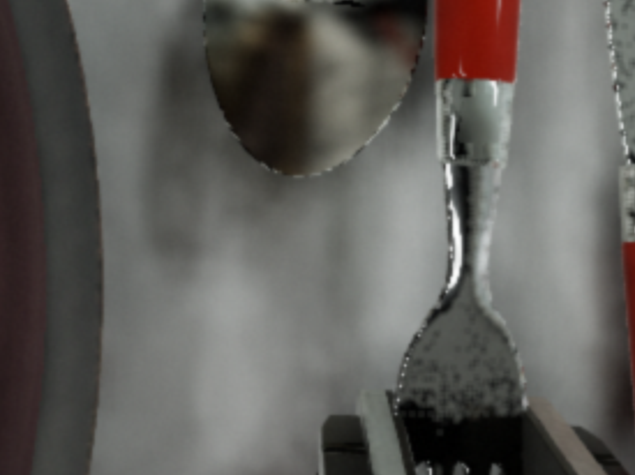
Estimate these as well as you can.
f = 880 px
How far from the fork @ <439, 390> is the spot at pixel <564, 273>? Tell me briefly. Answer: 4.2 centimetres or so.
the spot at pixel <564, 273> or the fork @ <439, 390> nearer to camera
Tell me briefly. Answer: the fork @ <439, 390>
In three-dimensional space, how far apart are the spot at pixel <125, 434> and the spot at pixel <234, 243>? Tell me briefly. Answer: Close to 4.3 centimetres.
